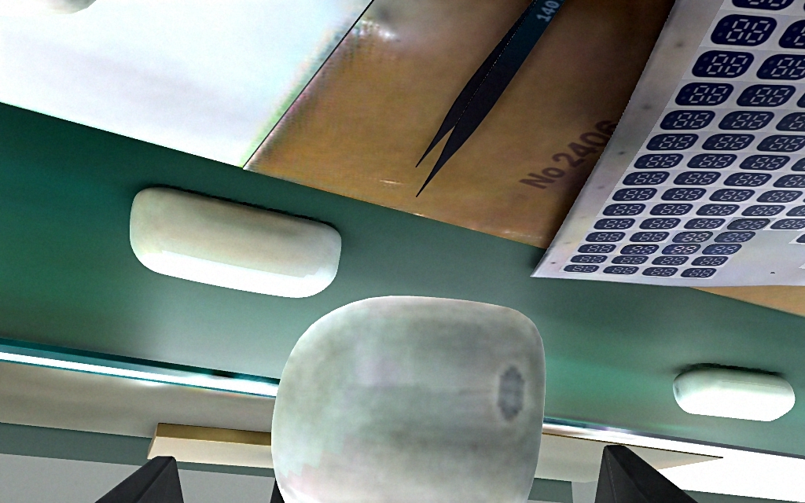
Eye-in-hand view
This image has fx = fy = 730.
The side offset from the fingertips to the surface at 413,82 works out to 0.3 inches to the right.
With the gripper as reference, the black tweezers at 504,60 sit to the right.
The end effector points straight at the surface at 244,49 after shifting 2.1 inches to the left and 1.1 inches up.
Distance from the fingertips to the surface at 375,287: 14.2 inches.
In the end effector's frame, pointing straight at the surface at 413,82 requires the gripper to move up.
